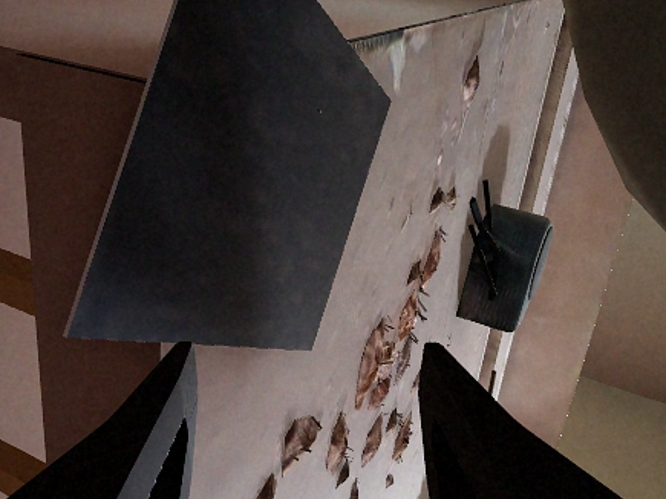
- At what distance from the camera does the dark grey scraper plate at (x=221, y=101) appear?
A) 157mm
B) 39mm
C) 314mm
D) 78mm
- A)
- i need the depth for the dark grey tape measure at (x=501, y=297)
A) 479mm
B) 281mm
- A)
- Looking at this photo, what's the depth of the surface at (x=143, y=267)?
A) 269mm
B) 493mm
C) 80mm
D) 147mm
- D)
